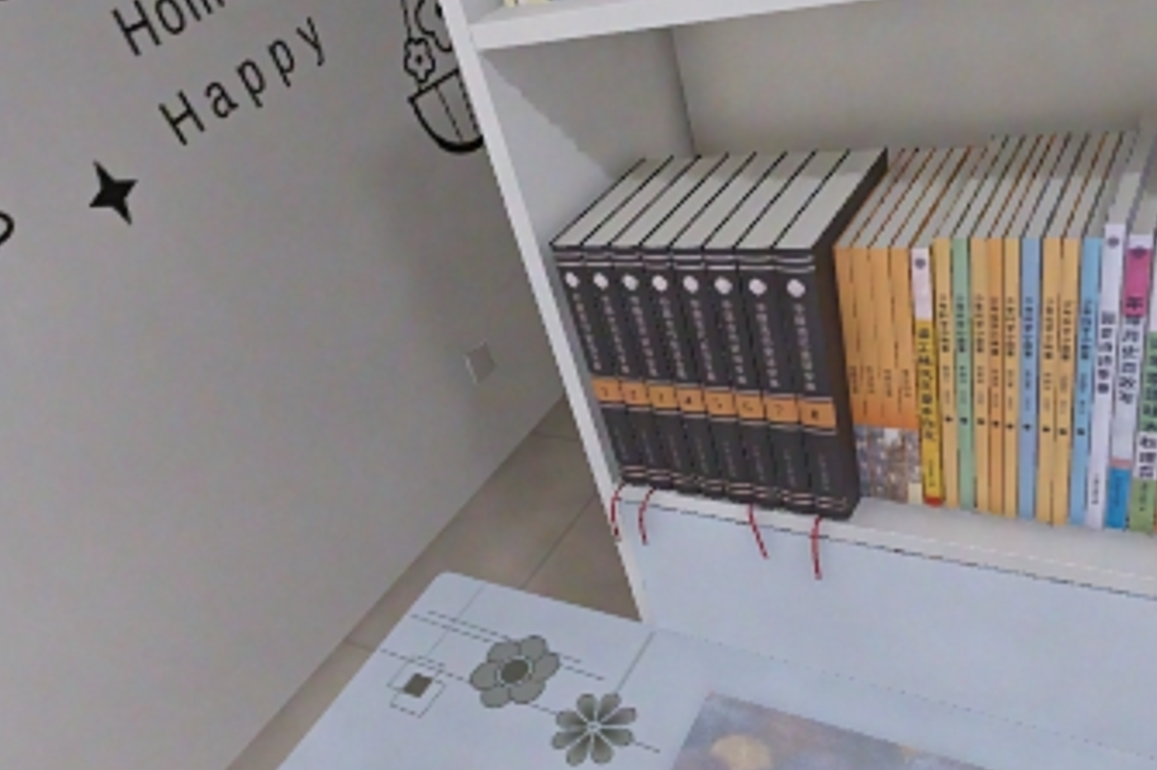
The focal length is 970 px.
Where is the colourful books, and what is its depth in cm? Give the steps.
Location: (1003, 329)
Edges: (993, 514), (1043, 135)
Apparent size = √((1043 − 993)² + (514 − 135)²) = 382 px
Physical size ≈ 27.8 cm
Distance = focal length × physical size ÷ apparent size = 970 × 27.8 ÷ 382 = 70.6 cm
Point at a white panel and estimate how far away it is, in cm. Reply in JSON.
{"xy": [903, 633], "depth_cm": 81.3}
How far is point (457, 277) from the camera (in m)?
2.410
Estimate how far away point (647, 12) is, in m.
0.588
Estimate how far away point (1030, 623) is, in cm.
73.3
